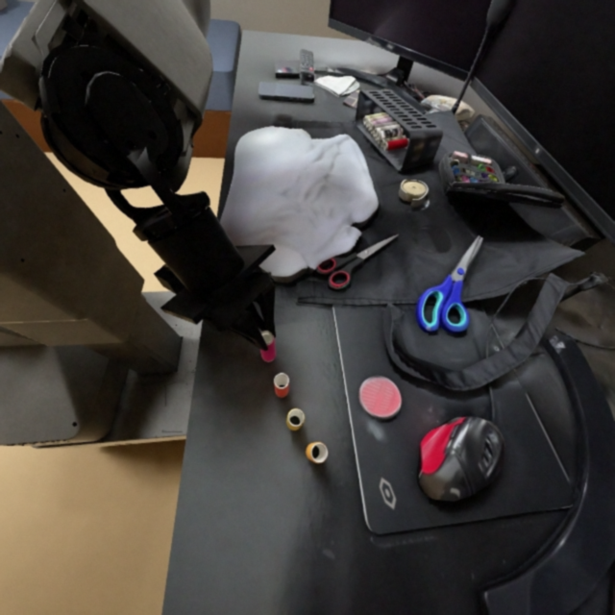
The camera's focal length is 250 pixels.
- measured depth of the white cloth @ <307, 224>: 44.1 centimeters
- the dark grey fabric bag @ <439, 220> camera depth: 46.8 centimeters
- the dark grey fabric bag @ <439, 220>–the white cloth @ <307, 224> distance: 25.0 centimeters
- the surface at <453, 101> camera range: 72.3 centimeters
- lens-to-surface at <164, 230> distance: 17.5 centimeters
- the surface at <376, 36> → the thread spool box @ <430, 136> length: 50.0 centimeters
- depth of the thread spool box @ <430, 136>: 49.9 centimeters
